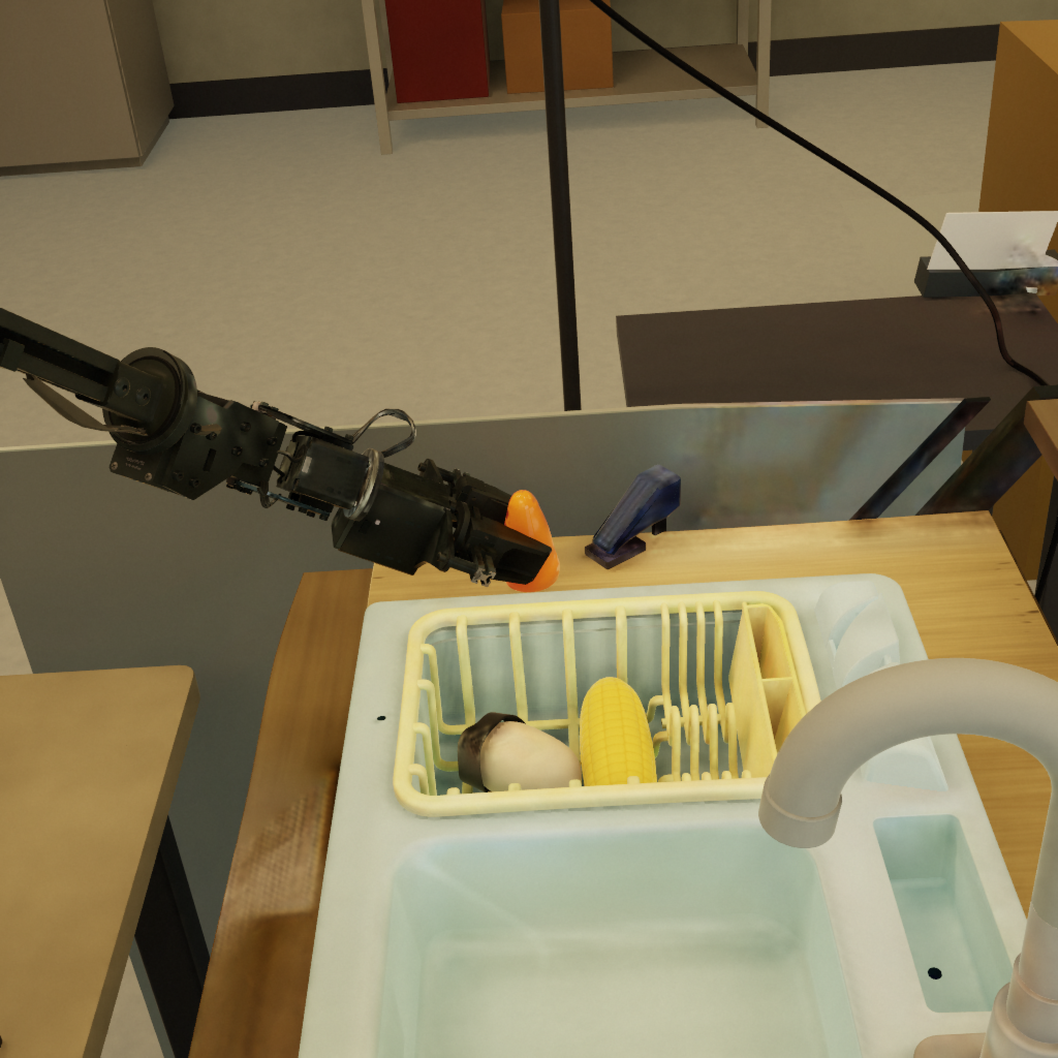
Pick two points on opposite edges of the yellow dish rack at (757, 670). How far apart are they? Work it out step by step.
Physical size ≈ 18.3 cm
Edges: (400, 714), (818, 691)
Apparent size = √((818 − 400)² + (714 − 691)²) = 419 px
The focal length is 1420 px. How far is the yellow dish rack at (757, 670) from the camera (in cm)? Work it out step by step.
Depth = focal length × physical size / apparent size = 1420 × 18.3 / 419 = 62.0 cm
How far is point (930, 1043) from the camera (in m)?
0.468
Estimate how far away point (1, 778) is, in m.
0.840
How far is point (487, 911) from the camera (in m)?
0.590
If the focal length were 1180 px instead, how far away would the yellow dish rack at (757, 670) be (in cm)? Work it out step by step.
Depth = focal length × physical size / apparent size = 1180 × 18.3 / 419 = 51.5 cm
